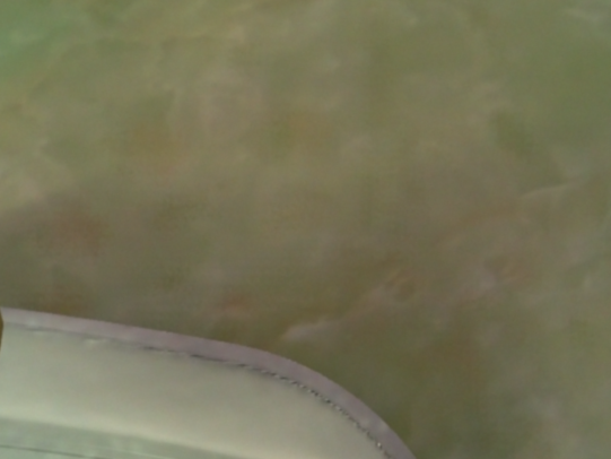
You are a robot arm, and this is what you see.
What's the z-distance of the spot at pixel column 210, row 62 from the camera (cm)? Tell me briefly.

The z-distance from the camera to the spot at pixel column 210, row 62 is 25.4 cm.

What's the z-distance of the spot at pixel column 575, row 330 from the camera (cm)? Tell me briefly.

The z-distance from the camera to the spot at pixel column 575, row 330 is 20.7 cm.

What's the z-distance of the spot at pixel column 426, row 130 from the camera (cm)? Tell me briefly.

The z-distance from the camera to the spot at pixel column 426, row 130 is 23.8 cm.

